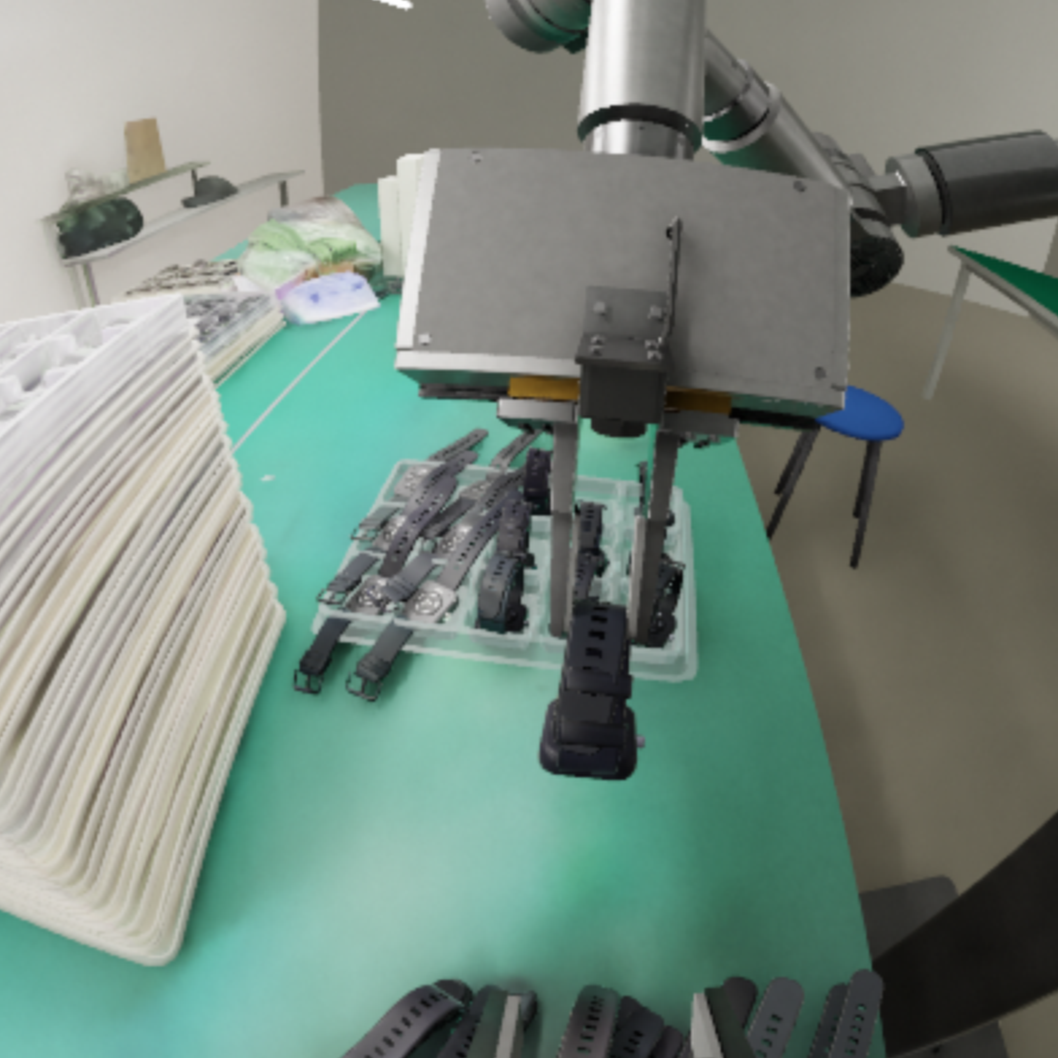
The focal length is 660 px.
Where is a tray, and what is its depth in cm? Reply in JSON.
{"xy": [155, 856], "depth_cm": 28.4}
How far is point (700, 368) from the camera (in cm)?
20.3
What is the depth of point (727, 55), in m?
0.277
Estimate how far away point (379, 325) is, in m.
1.008
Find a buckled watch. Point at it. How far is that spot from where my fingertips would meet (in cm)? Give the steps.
Where the fingertips would meet: at (607, 1018), depth ≈ 12.7 cm
Buckled watch: at (589, 697), depth ≈ 21.4 cm
Ahead = object depth − fingertip depth = 21.4 − 12.7 = 8.7 cm
Right of the fingertips ≈ -0.4 cm
Down from the fingertips ≈ -6.1 cm
Distance = √(ahead² + right² + down²) = √(8.7² + (-0.4)² + (-6.1)²) = 10.6 cm
